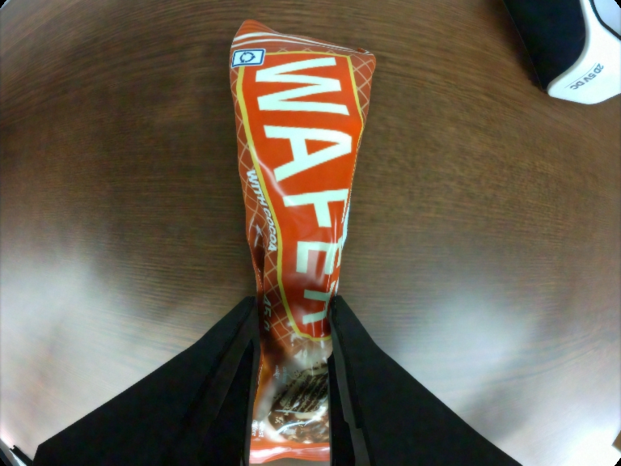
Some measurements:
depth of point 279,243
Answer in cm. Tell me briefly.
7.7 centimetres.
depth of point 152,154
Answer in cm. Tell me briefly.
10.6 centimetres.
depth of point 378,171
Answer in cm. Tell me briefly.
10.8 centimetres.
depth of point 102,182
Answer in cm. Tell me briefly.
10.6 centimetres.
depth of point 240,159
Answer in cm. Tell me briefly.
7.0 centimetres.
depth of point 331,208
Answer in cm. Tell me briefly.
6.7 centimetres.
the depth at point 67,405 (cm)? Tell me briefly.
The camera is 11.7 centimetres from point 67,405.
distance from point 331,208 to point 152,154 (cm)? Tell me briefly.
They're about 9.4 centimetres apart.
